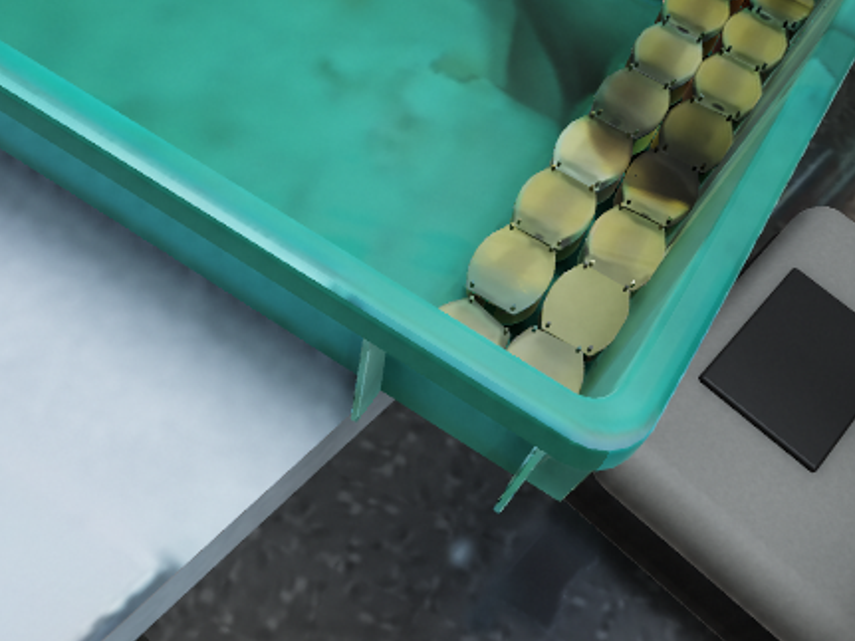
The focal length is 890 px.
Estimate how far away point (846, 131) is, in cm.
138.2
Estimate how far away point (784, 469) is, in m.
0.91
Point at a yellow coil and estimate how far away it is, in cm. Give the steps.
Location: (611, 147)
Edge pixels: (559, 138), (622, 172)
Size in the image = √((622 - 559)² + (172 - 138)²) = 72 px
True size ≈ 2.6 cm
Depth = focal length · true size / size in the image = 890 · 2.6 / 72 = 32.1 cm
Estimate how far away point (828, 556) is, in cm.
87.3
